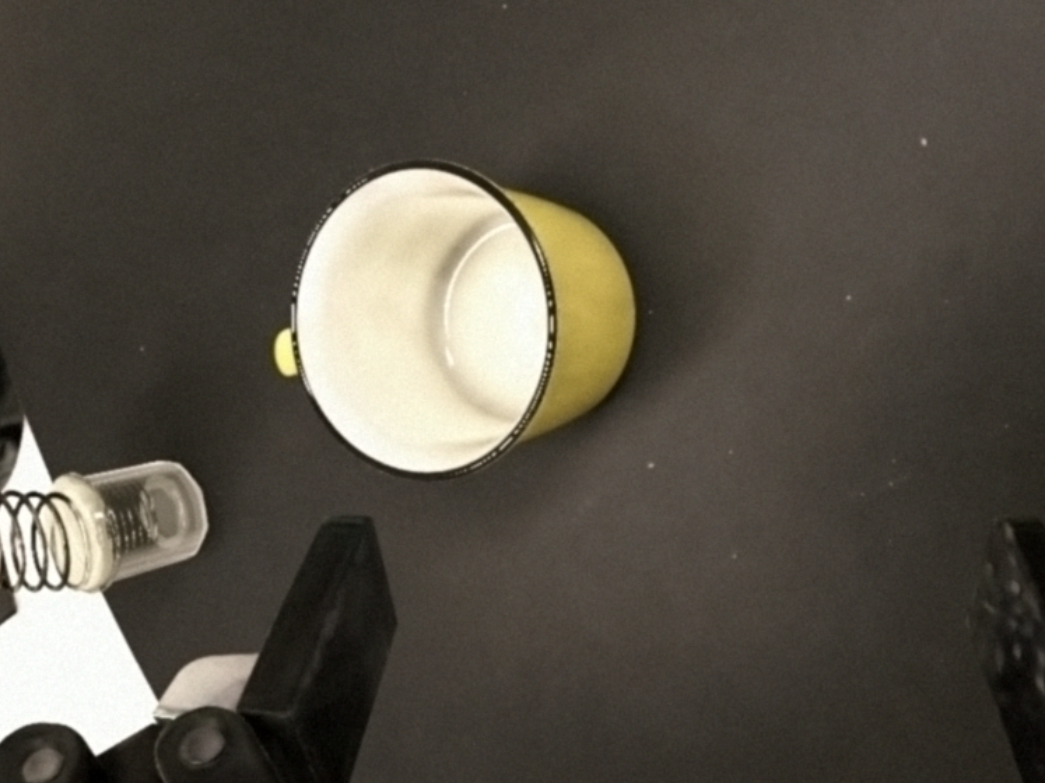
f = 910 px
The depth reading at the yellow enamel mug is 336 mm.
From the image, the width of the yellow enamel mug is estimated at 112 mm.
